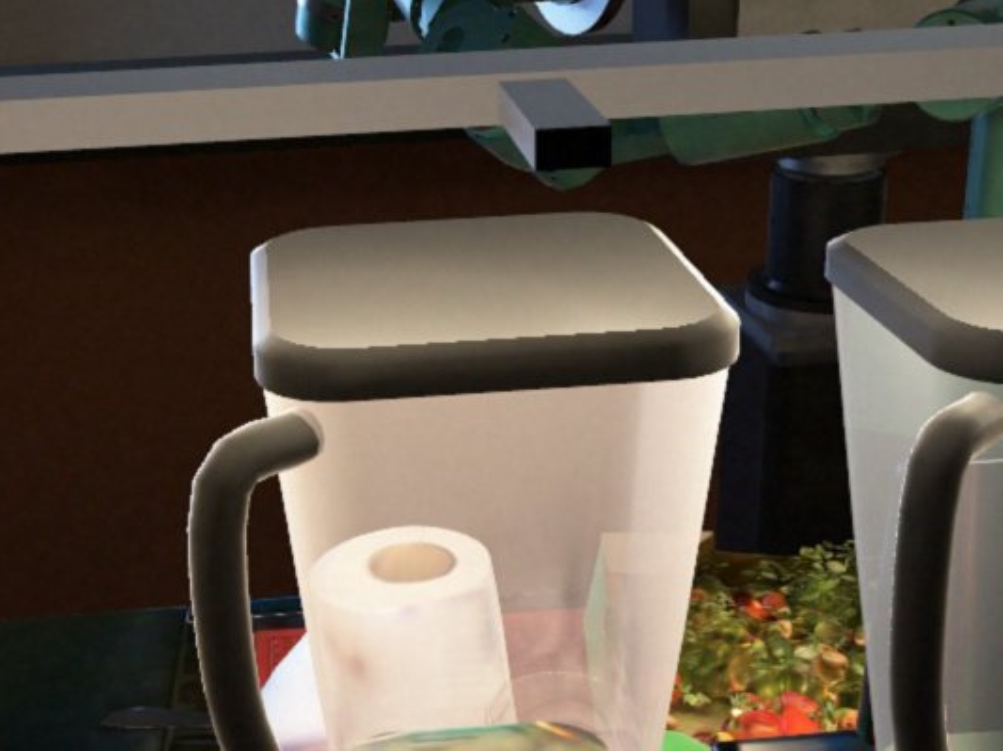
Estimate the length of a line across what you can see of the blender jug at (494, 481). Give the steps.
Real size ≈ 17.1 cm
Endpoints: (193, 481), (708, 481)
Size in the image = 708 - 193 = 515 px
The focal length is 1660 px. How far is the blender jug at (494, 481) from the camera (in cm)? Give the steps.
Distance from the camera = focal length * real size / size in the image = 1660 * 17.1 / 515 = 55.1 cm
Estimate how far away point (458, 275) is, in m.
0.586
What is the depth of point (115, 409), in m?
2.383
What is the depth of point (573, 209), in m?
2.343
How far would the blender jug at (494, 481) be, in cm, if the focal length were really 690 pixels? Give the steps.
Distance from the camera = focal length * real size / size in the image = 690 * 17.1 / 515 = 22.9 cm
